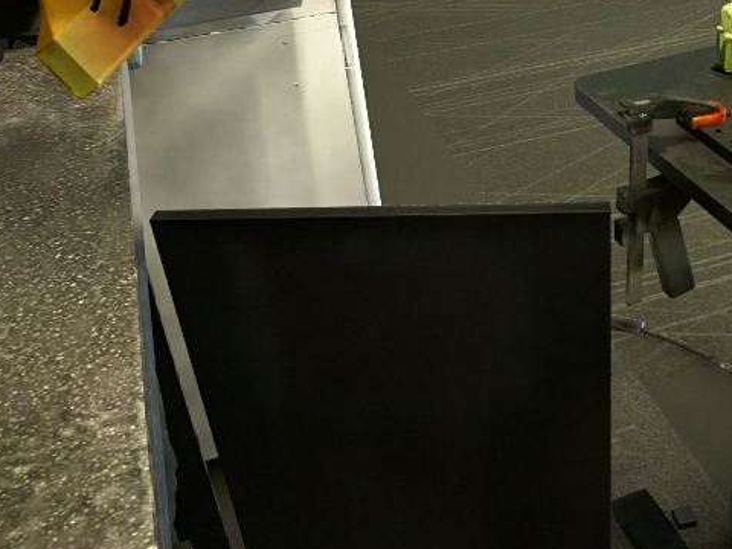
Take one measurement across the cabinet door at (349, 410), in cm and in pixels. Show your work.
Real size ~ 45.5 cm
Endpoints: (204, 410), (611, 410)
Apparent size = 611 - 204 = 407 px
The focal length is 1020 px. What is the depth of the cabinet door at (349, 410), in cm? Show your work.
Depth = focal length * real size / apparent size = 1020 * 45.5 / 407 = 114.0 cm
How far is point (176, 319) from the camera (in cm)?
148.1
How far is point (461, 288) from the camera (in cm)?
103.3
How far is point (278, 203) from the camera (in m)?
1.442
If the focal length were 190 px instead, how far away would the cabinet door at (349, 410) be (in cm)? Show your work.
Depth = focal length * real size / apparent size = 190 * 45.5 / 407 = 21.2 cm
